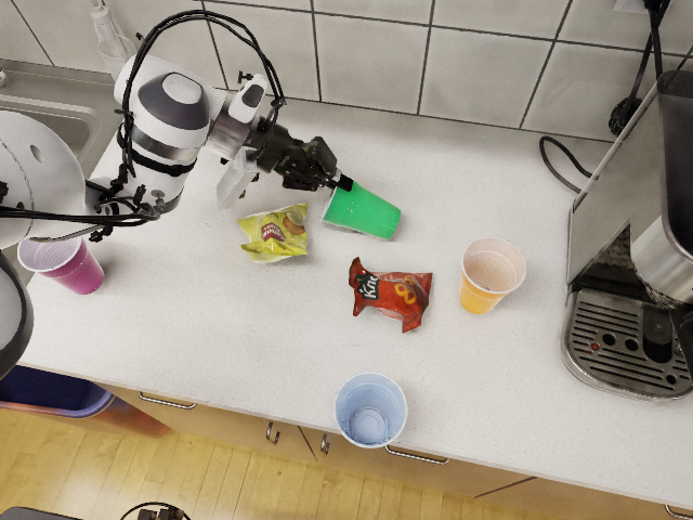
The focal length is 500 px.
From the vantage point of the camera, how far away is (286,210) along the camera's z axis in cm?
85.4

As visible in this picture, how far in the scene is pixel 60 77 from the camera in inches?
42.67

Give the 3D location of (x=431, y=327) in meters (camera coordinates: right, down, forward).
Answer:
(0.134, 0.107, 0.785)

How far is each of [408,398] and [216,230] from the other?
0.439 metres

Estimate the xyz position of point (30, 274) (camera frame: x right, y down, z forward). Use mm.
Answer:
(-536, 25, 844)

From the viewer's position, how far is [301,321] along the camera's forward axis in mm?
794

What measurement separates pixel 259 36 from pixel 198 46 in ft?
0.444

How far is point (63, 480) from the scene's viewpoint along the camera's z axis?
58.31 inches

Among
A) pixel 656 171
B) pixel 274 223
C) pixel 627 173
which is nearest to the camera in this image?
pixel 656 171

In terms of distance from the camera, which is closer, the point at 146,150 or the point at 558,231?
the point at 146,150

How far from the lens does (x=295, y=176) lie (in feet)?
2.537

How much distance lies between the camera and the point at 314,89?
1000 millimetres

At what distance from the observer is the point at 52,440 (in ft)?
5.045

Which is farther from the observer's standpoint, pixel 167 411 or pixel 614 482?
pixel 167 411

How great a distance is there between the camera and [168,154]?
607 millimetres

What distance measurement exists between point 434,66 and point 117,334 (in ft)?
2.325

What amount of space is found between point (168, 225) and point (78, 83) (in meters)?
0.444
